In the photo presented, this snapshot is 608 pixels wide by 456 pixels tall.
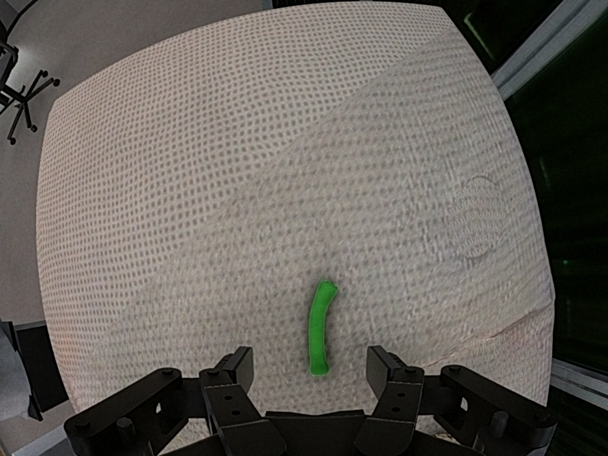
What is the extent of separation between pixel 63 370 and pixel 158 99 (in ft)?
1.213

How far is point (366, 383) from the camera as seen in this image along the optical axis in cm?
20.0

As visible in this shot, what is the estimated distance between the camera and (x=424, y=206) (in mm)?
219

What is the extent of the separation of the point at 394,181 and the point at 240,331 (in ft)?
0.615

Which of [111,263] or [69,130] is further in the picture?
[69,130]

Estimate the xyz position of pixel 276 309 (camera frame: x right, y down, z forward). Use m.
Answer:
(-0.023, 0.067, 0.210)

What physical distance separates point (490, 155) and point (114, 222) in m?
0.402

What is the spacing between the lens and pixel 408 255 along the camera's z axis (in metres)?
0.214

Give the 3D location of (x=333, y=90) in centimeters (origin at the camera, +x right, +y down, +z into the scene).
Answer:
(3.0, -13.6, 23.4)

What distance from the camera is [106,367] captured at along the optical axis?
0.201 m

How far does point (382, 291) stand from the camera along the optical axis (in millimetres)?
211

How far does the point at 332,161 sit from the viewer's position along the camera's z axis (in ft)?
0.737

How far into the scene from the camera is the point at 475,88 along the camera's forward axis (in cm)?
23.7

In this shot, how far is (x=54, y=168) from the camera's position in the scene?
9.06 inches

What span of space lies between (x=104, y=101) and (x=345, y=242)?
0.338 metres

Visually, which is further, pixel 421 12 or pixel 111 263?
pixel 421 12
